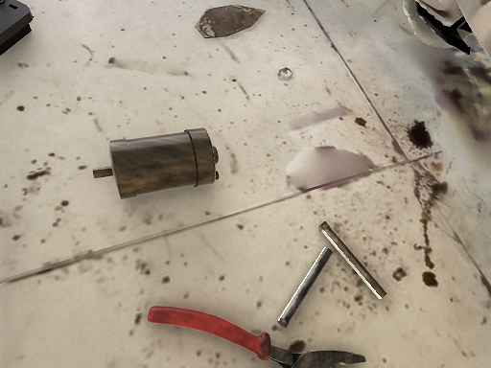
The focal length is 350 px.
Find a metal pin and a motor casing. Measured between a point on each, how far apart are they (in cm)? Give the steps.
Metal pin: at (317, 266), depth ≈ 31.6 cm
Motor casing: at (182, 160), depth ≈ 29.6 cm
Difference across the image ≈ 15.0 cm
Depth difference = 31.6 − 29.6 = 2.0 cm
Distance = √(difference across the image² + depth difference²) = √(15.0² + 2.0²) = 15.1 cm
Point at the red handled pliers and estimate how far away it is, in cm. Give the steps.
Position in the image: (179, 318)
Edges: (147, 314), (334, 364)
Apparent size = √((334 − 147)² + (364 − 314)²) = 194 px
Real size ≈ 14.9 cm
Depth = focal length × real size ÷ apparent size = 350 × 14.9 ÷ 194 = 26.9 cm
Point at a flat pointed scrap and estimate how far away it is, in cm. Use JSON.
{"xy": [211, 24], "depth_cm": 44.7}
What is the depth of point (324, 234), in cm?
33.8
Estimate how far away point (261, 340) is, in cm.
27.3
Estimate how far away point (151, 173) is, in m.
0.290
